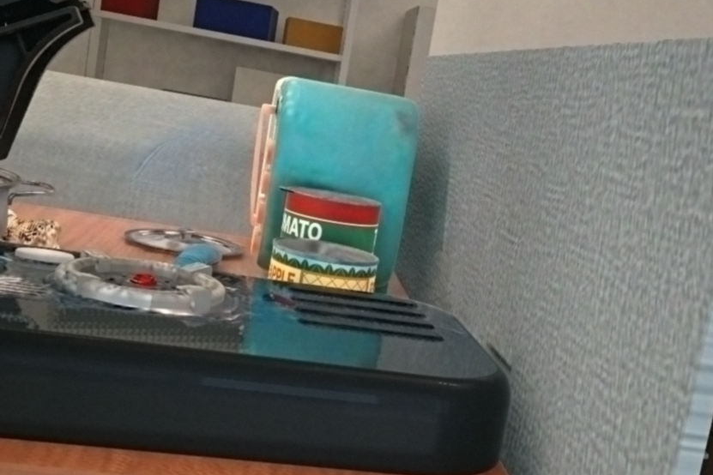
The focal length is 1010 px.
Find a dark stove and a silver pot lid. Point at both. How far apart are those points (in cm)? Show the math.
Dark stove: at (142, 334), depth ≈ 41.7 cm
Silver pot lid: at (148, 239), depth ≈ 83.8 cm
Difference across the image ≈ 12.9 cm
Depth difference = 83.8 - 41.7 = 42.1 cm
Total distance = √(difference across the image² + depth difference²) = √(12.9² + 42.1²) = 44.0 cm
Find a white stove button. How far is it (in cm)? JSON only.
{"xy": [37, 253], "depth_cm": 52.3}
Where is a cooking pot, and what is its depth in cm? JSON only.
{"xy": [7, 184], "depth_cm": 47.1}
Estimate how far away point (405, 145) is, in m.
0.74
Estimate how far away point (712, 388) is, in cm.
31.7
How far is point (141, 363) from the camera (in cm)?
40.1
